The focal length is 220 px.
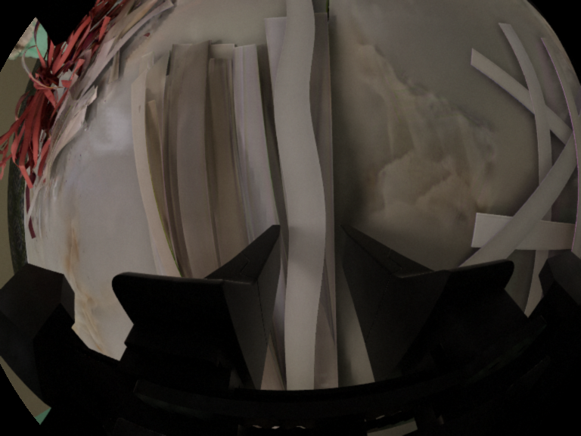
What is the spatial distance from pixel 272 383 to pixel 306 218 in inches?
4.43

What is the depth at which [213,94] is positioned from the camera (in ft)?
0.385

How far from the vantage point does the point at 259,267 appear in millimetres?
66

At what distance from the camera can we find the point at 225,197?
11.4cm

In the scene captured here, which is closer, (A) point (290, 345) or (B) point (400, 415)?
(B) point (400, 415)

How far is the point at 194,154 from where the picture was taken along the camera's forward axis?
11.3 cm

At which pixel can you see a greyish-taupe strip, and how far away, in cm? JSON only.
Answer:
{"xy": [187, 149], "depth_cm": 11.3}

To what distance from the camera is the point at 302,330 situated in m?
0.109

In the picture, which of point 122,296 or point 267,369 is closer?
point 122,296

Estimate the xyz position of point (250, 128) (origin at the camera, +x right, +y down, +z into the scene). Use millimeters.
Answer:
(-22, -49, 115)

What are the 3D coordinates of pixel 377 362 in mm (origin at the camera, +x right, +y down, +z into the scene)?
(31, 52, 65)

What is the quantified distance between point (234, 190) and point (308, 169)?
4.0 centimetres

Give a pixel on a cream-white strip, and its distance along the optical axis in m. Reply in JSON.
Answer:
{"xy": [150, 200], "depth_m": 0.114}

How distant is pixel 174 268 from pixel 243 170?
0.220ft

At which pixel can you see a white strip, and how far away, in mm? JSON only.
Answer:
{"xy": [299, 370], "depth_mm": 112}

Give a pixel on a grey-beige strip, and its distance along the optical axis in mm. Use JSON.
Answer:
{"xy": [223, 147], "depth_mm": 115}

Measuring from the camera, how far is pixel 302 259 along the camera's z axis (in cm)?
10.6

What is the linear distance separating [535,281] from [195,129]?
24.8 cm

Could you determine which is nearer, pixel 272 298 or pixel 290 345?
pixel 272 298

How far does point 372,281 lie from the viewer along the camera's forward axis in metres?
0.071

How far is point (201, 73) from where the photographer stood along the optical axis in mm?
118
